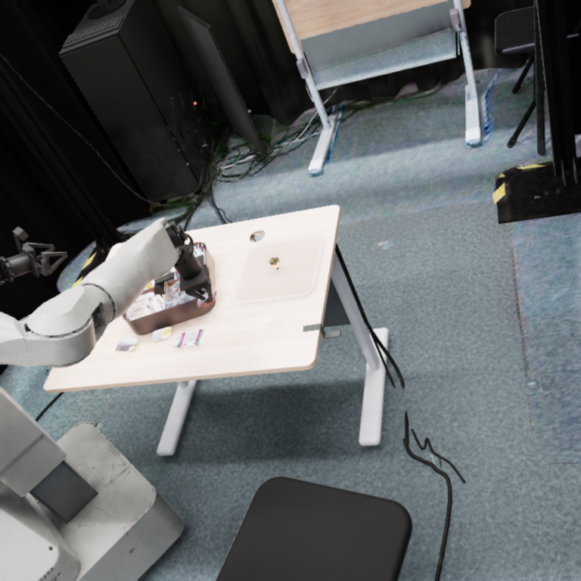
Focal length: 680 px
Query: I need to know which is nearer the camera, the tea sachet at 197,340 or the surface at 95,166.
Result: the tea sachet at 197,340
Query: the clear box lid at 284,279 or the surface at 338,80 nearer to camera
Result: the clear box lid at 284,279
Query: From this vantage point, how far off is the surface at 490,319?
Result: 2.30 metres
